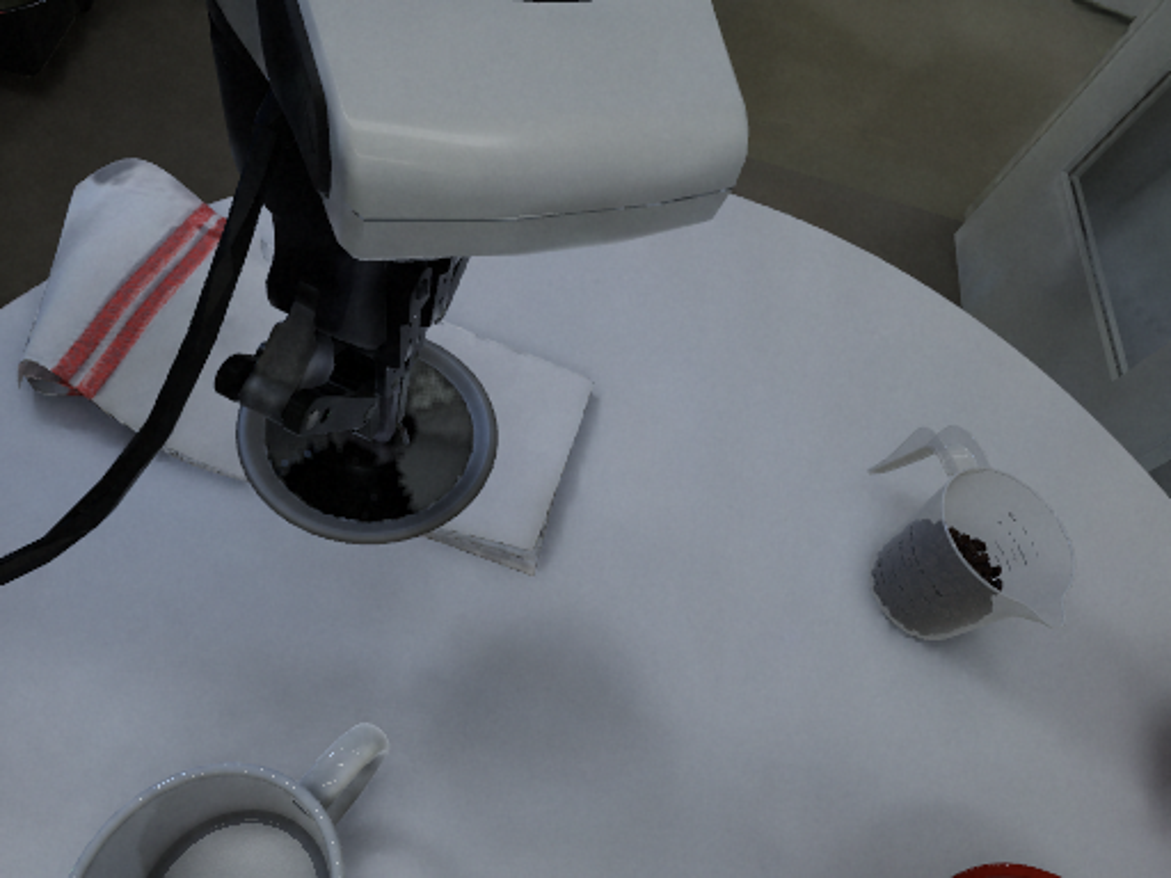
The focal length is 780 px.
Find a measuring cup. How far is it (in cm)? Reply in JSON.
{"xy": [931, 593], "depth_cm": 43.3}
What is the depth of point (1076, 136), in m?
1.643
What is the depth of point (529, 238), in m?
0.112
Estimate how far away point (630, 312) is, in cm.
55.5
